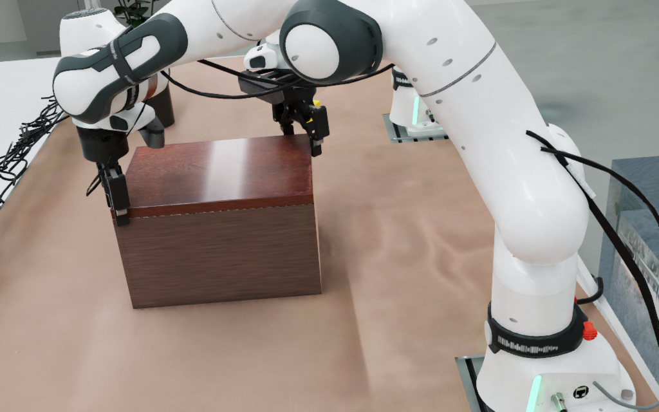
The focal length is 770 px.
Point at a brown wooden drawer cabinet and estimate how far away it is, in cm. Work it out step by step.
Position in the image: (210, 232)
Opposite edges: (114, 229), (316, 213)
Size in the image = sqrt((316 - 114)^2 + (229 - 213)^2) = 203 px
Real size: about 34.8 cm
Depth = focal length * real size / size in the image = 770 * 34.8 / 203 = 132.0 cm
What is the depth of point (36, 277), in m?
1.53
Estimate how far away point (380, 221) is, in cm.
163.0
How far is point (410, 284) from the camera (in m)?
1.42
